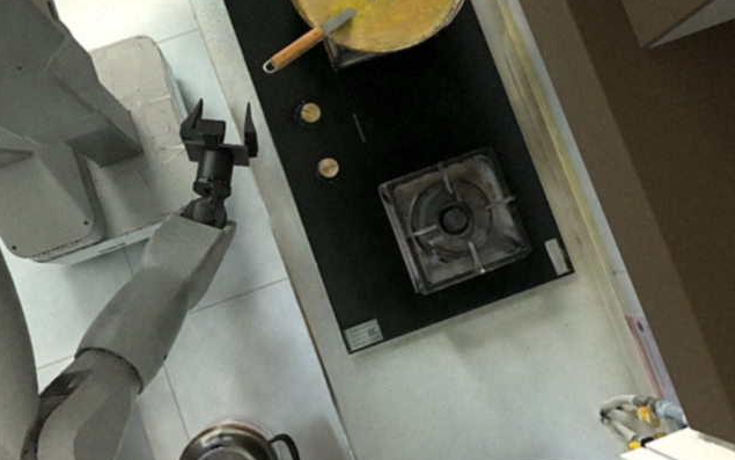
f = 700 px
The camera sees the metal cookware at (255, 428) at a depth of 1.93 metres.
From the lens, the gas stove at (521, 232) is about 1.26 metres away.
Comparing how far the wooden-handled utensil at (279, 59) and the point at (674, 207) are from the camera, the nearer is the point at (674, 207).
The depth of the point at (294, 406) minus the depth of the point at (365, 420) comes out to 0.75 metres.
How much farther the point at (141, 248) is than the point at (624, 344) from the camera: 0.70 metres.
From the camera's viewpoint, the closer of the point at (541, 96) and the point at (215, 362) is the point at (541, 96).
